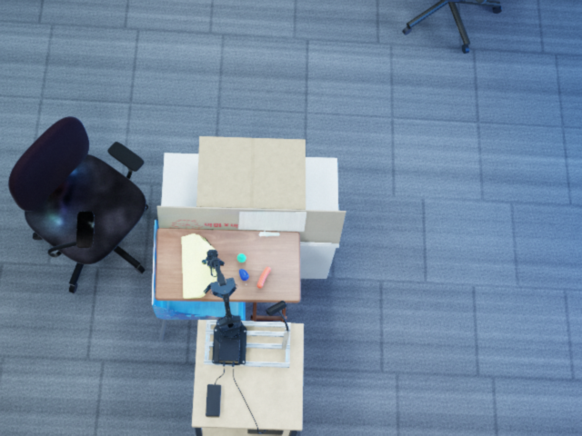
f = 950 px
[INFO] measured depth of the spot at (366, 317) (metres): 5.0
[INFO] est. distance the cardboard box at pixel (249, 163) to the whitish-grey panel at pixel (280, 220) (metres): 0.3
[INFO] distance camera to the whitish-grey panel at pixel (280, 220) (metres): 4.4
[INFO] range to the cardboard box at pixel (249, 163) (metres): 4.4
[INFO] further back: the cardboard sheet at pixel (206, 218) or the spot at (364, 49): spot at (364, 49)
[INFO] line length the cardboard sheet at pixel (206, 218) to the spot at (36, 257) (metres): 1.2
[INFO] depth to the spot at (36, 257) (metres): 5.0
